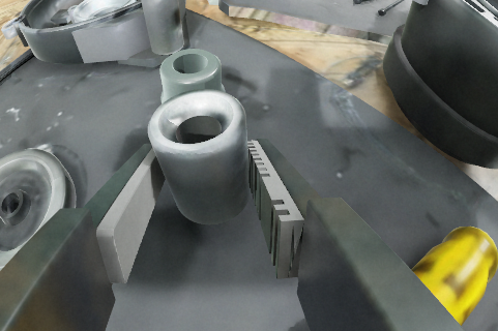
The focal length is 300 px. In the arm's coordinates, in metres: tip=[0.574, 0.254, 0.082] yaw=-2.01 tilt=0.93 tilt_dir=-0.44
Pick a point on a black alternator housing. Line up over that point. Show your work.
Black alternator housing: at (475, 56)
Going straight down, the gripper lands at: (210, 203)
Error right in the image: about 0.127 m
Error up in the image: about 0.035 m
Image right, in the arm's axes = (cos(yaw), sin(yaw)) = (cos(-2.01), sin(-2.01)) = (-0.425, -0.905)
Image up, in the arm's axes = (-sin(yaw), cos(yaw)) = (0.905, -0.425)
Move = error right * image right + error up * image up = 0.127 * (-0.425, -0.905) + 0.035 * (0.905, -0.425) = (-0.022, -0.130) m
Goal = tip + move = (0.574, 0.254) + (-0.022, -0.130) = (0.552, 0.124) m
Length of the move = sqrt((-0.022)^2 + (-0.130)^2) = 0.132 m
Lined up before the move (within 0.02 m)? 0.132 >= 0.02, so no
